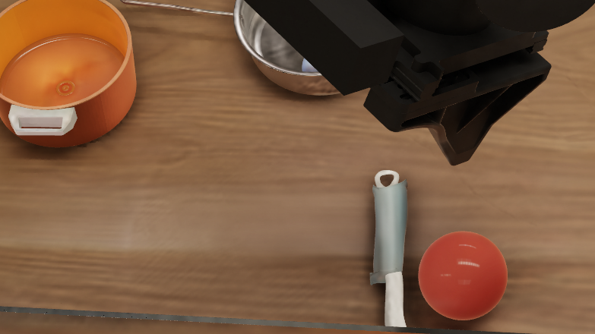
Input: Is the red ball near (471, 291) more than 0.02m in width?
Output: Yes.
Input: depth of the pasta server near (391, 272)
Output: 1.087m.
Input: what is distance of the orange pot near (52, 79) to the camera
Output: 1.179m.
